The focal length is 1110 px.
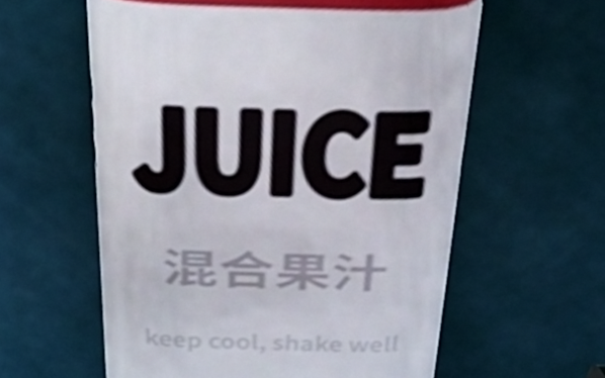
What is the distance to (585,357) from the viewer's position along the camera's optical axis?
251 mm

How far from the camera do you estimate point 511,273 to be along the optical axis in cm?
24.0

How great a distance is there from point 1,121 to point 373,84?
0.314 feet

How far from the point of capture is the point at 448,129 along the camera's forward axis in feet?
0.53

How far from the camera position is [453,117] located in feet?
0.52

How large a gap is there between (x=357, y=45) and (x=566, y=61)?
0.255 ft

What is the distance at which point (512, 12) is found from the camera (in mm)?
211

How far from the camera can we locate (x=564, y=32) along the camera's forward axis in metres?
0.21

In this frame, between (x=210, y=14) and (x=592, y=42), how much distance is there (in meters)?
0.09

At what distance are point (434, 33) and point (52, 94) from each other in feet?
0.31

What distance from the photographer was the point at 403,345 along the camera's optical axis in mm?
177

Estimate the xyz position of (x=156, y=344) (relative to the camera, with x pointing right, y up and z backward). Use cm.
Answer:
(-2.3, -2.5, -17.6)

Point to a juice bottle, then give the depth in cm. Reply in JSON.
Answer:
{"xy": [249, 277], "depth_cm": 16.9}

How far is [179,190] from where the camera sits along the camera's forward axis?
6.37 inches

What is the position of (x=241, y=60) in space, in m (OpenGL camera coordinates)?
(-0.008, 0.018, -0.152)
